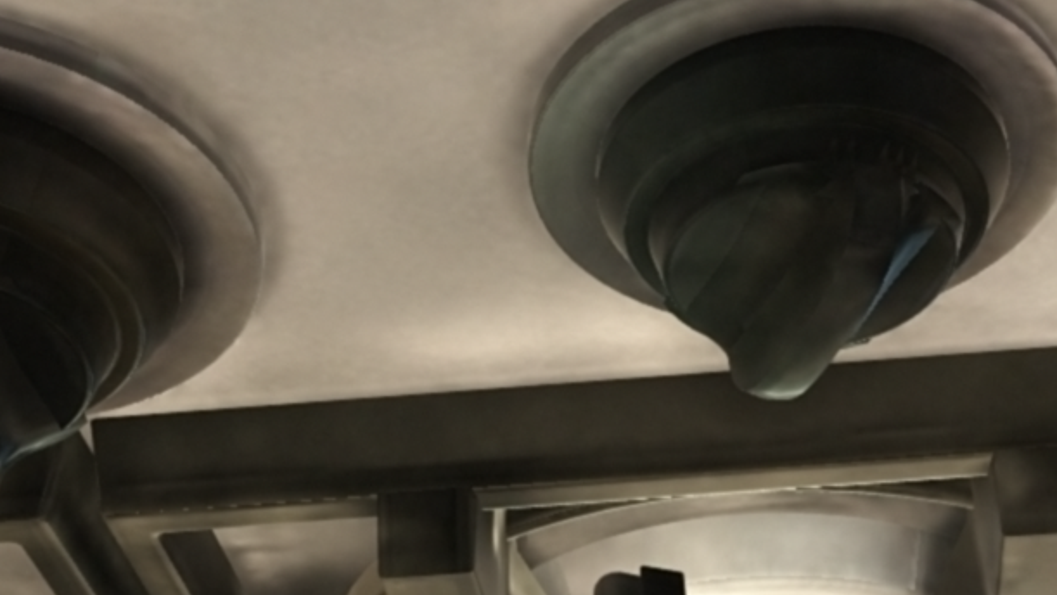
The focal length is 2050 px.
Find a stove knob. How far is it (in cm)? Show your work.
Pixel: (793, 177)
Endpoints: (662, 297), (951, 57)
Apparent span = √((951 − 662)² + (297 − 57)²) = 376 px
True span ≈ 3.2 cm
Distance = focal length × true span ÷ apparent span = 2050 × 3.2 ÷ 376 = 17.4 cm
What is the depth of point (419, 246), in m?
0.198
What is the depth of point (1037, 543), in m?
0.208
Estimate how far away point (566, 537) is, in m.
0.244
